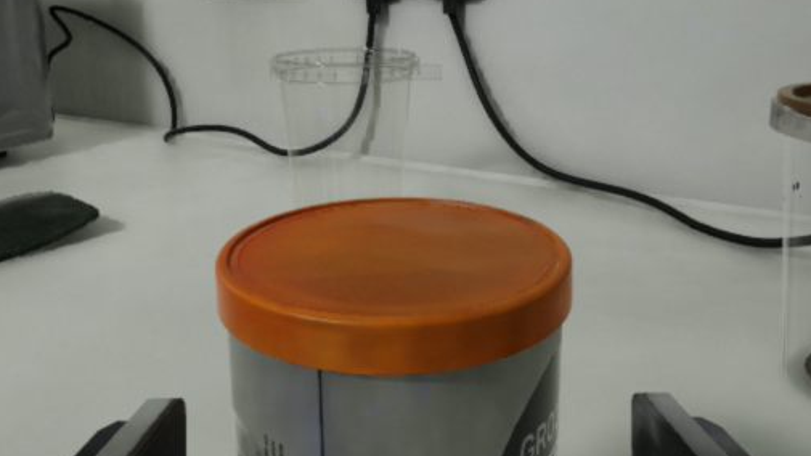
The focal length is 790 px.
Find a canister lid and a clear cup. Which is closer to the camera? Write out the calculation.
Canister lid: pixel (487, 309), depth ≈ 13.8 cm
Clear cup: pixel (326, 135), depth ≈ 51.0 cm
Comparison: 13.8 < 51.0
Answer: canister lid
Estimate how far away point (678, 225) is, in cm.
59.0
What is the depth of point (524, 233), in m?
0.180
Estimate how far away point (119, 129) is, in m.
0.970
